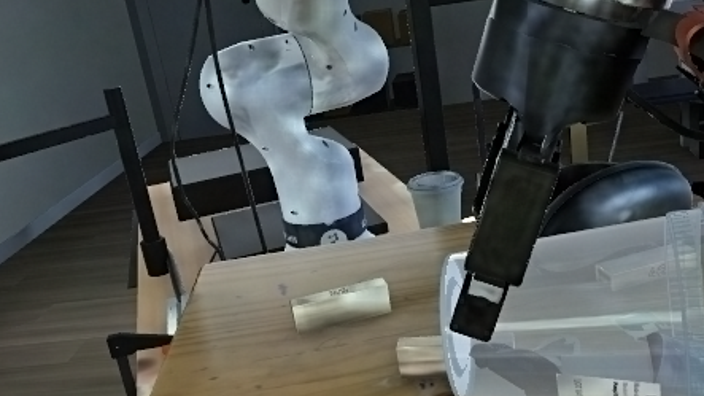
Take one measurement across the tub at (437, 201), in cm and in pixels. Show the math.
True size ≈ 7.6 cm
Edges: (413, 202), (460, 195)
Size in pixels = √((460 − 413)² + (202 − 195)²) = 48 px
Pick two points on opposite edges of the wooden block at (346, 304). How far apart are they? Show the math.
True size ≈ 7.5 cm
Edges: (292, 318), (387, 294)
Size in pixels = √((387 − 292)² + (318 − 294)²) = 98 px
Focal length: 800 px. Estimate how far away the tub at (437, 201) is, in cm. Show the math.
Distance = focal length × true size ÷ size in pixels = 800 × 7.6 ÷ 48 = 126.7 cm
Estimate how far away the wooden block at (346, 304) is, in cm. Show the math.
Distance = focal length × true size ÷ size in pixels = 800 × 7.5 ÷ 98 = 61.2 cm
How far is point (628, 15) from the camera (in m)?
0.36
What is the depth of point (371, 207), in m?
1.63
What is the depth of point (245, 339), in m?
0.62
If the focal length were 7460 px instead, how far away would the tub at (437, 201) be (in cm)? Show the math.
Distance = focal length × true size ÷ size in pixels = 7460 × 7.6 ÷ 48 = 1181.2 cm
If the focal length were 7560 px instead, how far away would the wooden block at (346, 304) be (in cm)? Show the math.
Distance = focal length × true size ÷ size in pixels = 7560 × 7.5 ÷ 98 = 578.6 cm
